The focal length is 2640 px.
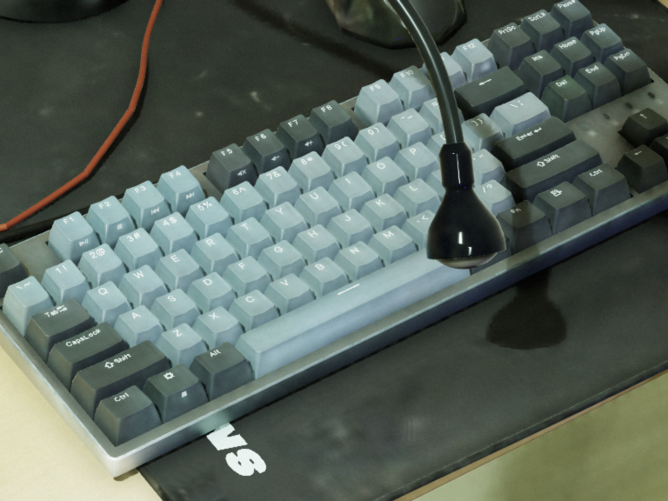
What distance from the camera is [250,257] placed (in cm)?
117.9

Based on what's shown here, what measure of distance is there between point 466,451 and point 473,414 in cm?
2.3

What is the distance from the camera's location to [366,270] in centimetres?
118.0

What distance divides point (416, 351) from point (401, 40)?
22.3cm

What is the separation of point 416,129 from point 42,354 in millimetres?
219

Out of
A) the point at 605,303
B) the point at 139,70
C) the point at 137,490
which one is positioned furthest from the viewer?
the point at 139,70

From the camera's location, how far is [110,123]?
129.8 cm

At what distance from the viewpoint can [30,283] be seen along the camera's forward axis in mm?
1155

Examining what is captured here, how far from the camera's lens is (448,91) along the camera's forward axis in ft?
3.536

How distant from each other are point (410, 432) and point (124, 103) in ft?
0.869

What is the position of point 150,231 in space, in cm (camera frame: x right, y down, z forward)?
(-8.3, -0.8, 119.0)

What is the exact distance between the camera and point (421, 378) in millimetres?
1166

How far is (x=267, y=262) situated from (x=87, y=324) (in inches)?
3.51

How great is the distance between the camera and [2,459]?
3.700ft

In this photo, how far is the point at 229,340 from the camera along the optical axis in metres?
1.148

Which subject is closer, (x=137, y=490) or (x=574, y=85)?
(x=137, y=490)

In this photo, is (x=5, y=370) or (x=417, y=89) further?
(x=417, y=89)

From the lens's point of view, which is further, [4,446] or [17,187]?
[17,187]

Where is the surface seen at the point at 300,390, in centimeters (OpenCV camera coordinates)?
(-1.5, 6.2, 115.9)

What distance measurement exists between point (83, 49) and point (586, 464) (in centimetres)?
41.3

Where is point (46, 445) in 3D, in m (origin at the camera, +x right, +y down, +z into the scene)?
(-0.124, 0.084, 1.135)

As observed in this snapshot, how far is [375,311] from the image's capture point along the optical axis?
1167 millimetres

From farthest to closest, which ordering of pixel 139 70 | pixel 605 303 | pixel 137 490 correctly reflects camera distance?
1. pixel 139 70
2. pixel 605 303
3. pixel 137 490
